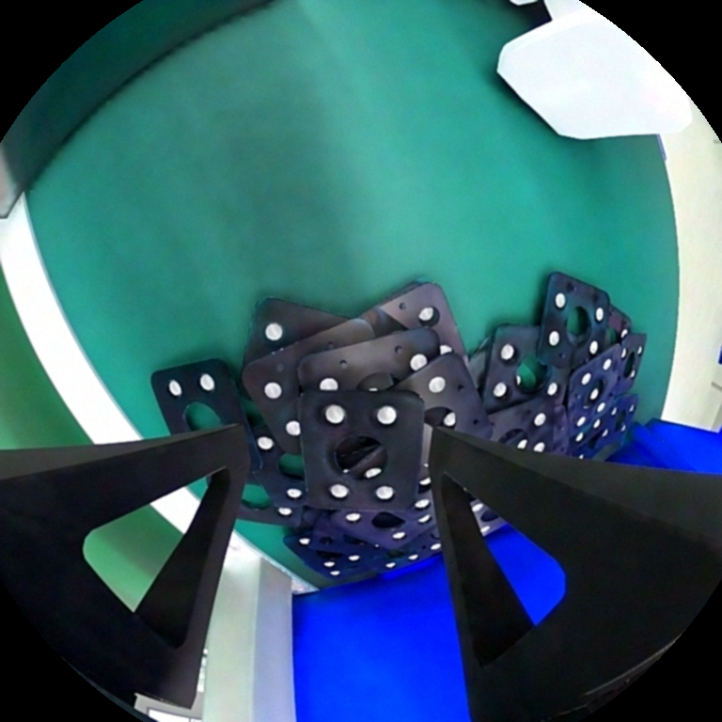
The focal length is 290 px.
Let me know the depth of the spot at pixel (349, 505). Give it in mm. 112 millimetres
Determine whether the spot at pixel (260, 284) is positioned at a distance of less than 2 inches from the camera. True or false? false
